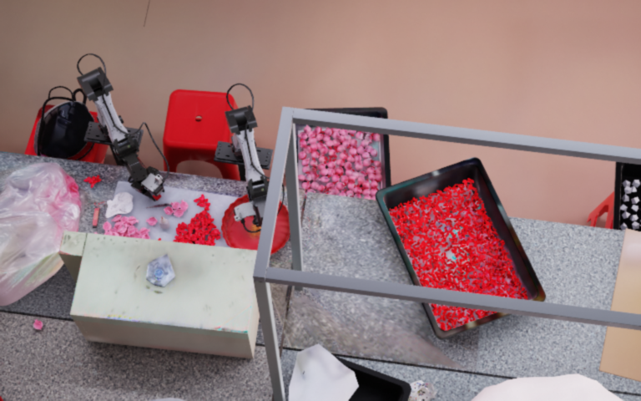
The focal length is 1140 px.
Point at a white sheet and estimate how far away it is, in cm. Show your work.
Pixel: (119, 200)
Edges: (107, 206), (131, 201)
Size in the image = √((131 - 107)² + (206 - 201)²) = 25 px
Actual size ≈ 8.9 cm
Distance = focal length × actual size / size in the image = 1140 × 8.9 / 25 = 405.8 cm
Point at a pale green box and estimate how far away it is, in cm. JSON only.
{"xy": [138, 316], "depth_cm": 369.7}
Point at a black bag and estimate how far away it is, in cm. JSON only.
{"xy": [51, 129], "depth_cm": 448.8}
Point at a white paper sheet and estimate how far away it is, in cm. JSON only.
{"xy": [157, 212], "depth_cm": 415.9}
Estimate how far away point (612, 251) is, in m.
4.084
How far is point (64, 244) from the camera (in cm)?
380.5
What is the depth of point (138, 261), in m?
3.775
